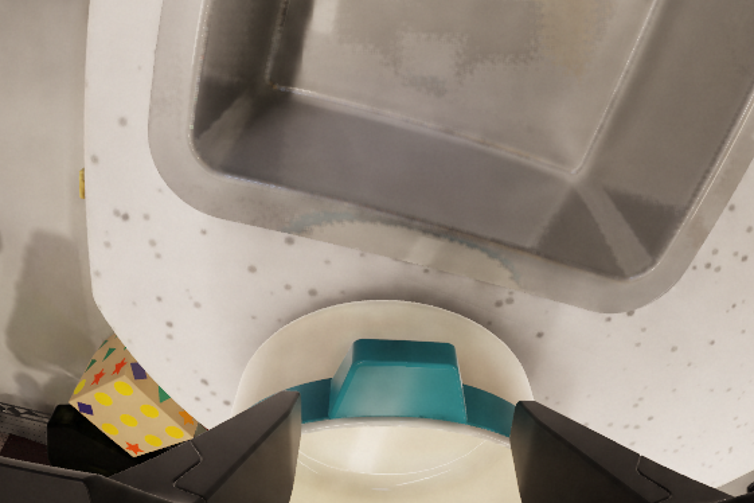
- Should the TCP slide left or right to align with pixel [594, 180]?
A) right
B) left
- A
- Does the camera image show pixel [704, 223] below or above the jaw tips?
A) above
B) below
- A
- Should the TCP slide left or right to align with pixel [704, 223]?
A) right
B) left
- A
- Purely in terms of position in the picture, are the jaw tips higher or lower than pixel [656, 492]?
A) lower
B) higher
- B
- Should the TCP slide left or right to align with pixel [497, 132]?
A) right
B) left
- A
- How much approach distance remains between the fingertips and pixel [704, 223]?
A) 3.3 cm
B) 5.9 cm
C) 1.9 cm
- B
